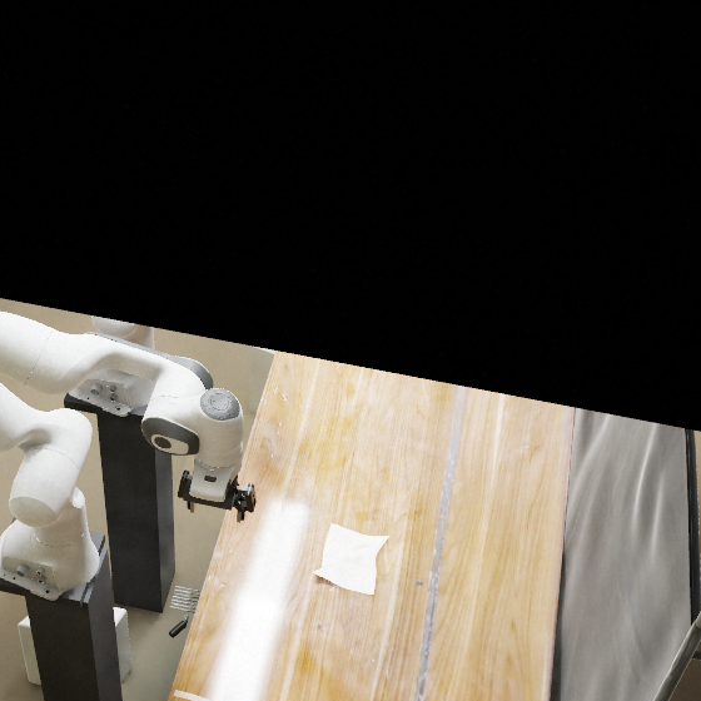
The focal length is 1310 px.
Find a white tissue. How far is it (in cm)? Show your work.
Position in the image: (358, 550)
Edges: (323, 550), (375, 564)
Apparent span = √((375 - 323)² + (564 - 550)²) = 54 px
Real span ≈ 11.6 cm
Distance = focal length × real span / apparent span = 1310 × 11.6 / 54 = 281.4 cm
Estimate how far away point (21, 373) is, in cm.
225.1
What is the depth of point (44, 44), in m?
1.389
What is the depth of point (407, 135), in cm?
130.7
